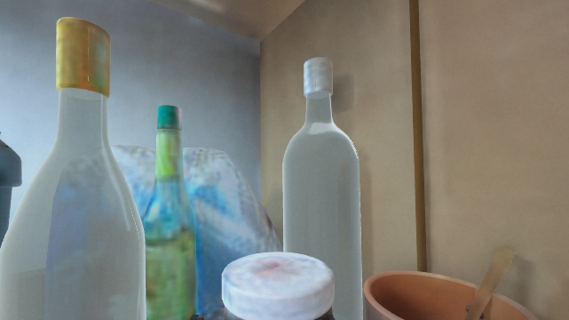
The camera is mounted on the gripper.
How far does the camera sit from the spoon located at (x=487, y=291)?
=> Somewhere near 17.5 centimetres.
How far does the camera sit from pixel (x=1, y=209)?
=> Somewhere near 12.8 centimetres.
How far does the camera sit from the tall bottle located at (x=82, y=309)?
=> Somewhere near 11.1 centimetres.
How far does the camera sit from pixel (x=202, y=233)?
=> Somewhere near 25.0 centimetres.
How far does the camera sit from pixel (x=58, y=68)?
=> Somewhere near 13.6 centimetres.
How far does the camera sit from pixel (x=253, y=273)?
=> Somewhere near 16.2 centimetres.
